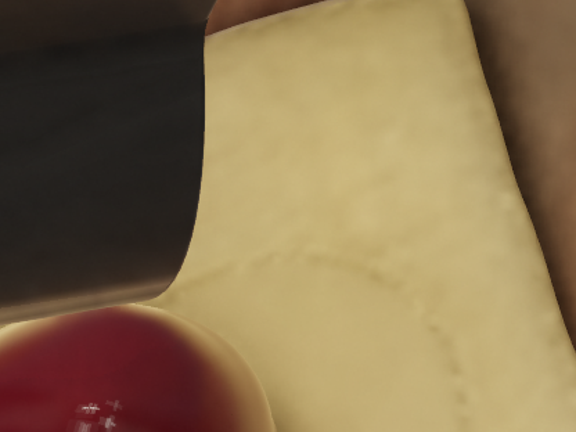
Question: I need the actual distance from pixel <20, 193> to pixel <212, 33>, not the on-screen one. Report lengths in centimeters.
Answer: 23.4

Question: closer one? pixel <18, 195> / pixel <344, 382>
Answer: pixel <18, 195>

Question: What distance separates pixel <269, 287> from the camera in centimeters?
Answer: 60.4

Question: From the camera's point of view, is pixel <212, 33> or pixel <20, 193> farther away?
Answer: pixel <212, 33>

Question: I'm wondering how far pixel <344, 382> is from pixel <18, 195>. Report lengths in centimeters.
Answer: 21.3

